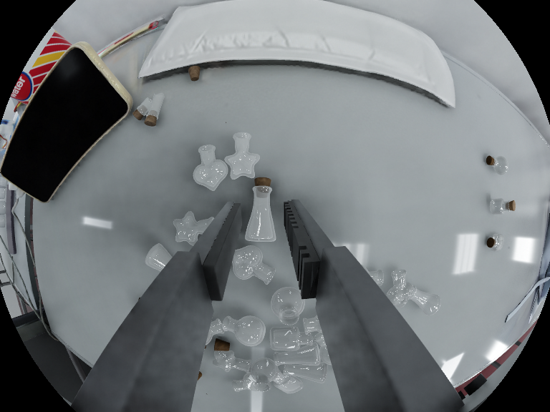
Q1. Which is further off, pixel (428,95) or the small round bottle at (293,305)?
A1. Pixel (428,95), it's more distant.

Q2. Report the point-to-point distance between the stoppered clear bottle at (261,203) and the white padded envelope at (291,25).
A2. The distance is about 4.8 inches.

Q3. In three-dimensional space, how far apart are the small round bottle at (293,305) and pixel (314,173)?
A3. Close to 2.8 inches.

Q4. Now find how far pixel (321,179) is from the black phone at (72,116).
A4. Looks like 7.5 inches.

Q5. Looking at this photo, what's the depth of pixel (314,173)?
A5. Around 4.3 inches.

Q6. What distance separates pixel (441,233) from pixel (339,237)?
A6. They're about 3.2 inches apart.

